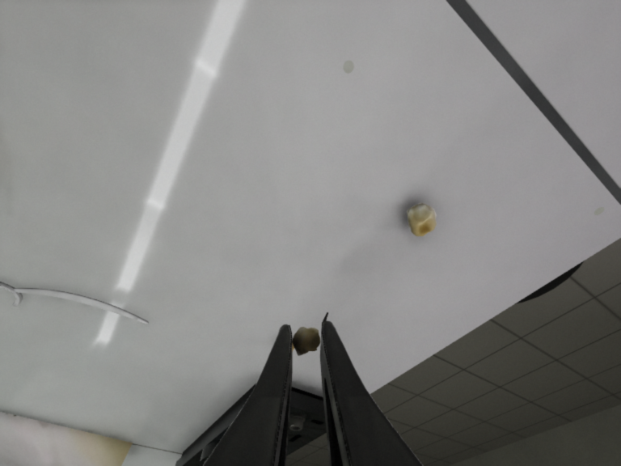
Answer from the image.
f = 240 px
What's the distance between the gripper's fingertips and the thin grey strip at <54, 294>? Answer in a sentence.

The gap from the gripper tips to the thin grey strip at <54, 294> is around 14.1 cm.

